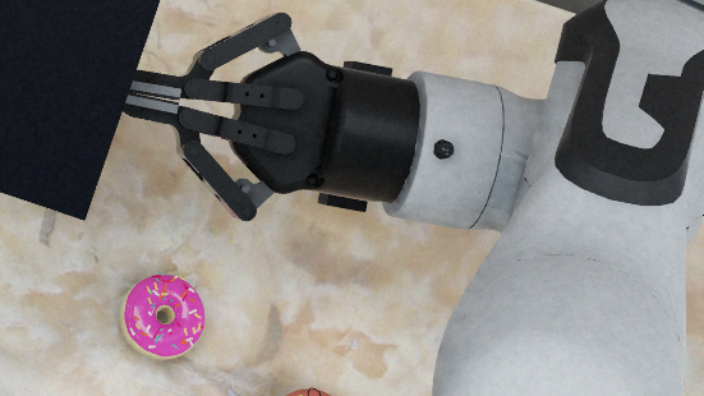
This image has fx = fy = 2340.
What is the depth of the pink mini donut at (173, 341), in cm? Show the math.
Real size ≈ 5.6 cm
Edges: (132, 346), (192, 286)
Size in pixels = √((192 − 132)² + (346 − 286)²) = 85 px
Depth = focal length × real size ÷ size in pixels = 2340 × 5.6 ÷ 85 = 154.2 cm
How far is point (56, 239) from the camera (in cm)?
152.9
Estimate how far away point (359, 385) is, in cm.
154.8
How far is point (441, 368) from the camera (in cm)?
102.5
